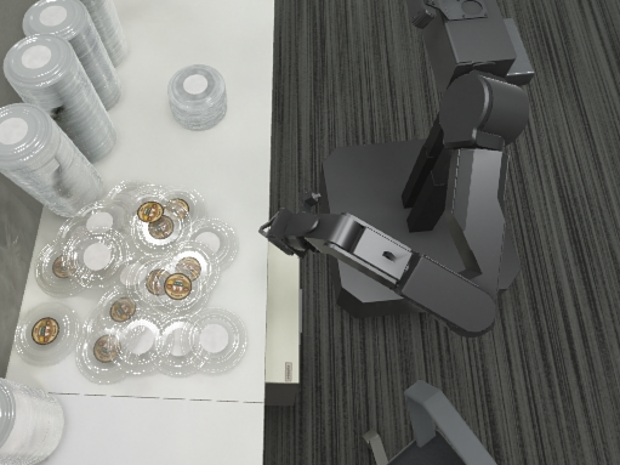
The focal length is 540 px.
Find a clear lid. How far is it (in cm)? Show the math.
Location: (119, 328)
Edge pixels: (103, 361), (120, 304)
Size in the image = √((120 − 103)² + (361 − 304)²) = 59 px
Actual size ≈ 12.8 cm
Depth = focal length × actual size ÷ size in the image = 540 × 12.8 ÷ 59 = 117.2 cm
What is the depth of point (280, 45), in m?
2.558
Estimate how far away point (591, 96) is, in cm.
236.6
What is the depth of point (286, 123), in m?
2.366
